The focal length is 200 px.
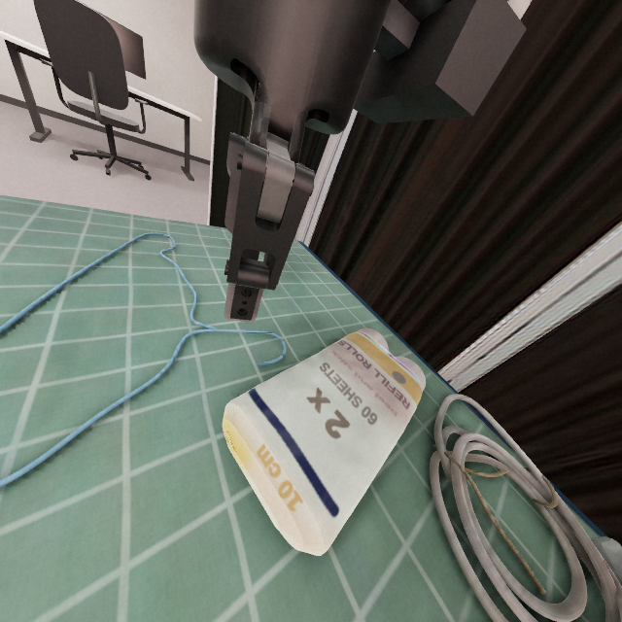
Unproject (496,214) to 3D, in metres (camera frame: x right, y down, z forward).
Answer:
(0.326, -0.170, 0.354)

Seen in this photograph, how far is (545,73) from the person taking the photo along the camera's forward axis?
11.47 inches

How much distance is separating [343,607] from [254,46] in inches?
10.05

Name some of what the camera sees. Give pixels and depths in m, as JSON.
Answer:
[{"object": "thin blue wire", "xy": [22, 312], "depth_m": 0.160}]

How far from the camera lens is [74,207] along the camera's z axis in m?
0.299

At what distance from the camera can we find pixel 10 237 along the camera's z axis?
0.711 feet

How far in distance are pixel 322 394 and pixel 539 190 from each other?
17.99 inches

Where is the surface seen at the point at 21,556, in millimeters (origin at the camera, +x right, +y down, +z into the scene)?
(-127, 107, 88)

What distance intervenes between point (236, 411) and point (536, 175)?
20.39 inches

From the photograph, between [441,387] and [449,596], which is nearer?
[449,596]

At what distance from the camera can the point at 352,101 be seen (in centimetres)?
9.4

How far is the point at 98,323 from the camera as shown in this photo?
0.179 metres

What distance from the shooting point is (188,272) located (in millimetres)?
275

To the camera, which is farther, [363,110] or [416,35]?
[363,110]

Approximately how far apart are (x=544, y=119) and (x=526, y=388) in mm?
426

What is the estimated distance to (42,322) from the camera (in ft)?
0.536

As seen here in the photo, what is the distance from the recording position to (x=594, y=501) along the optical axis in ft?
0.993

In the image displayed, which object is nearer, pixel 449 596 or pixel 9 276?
pixel 449 596
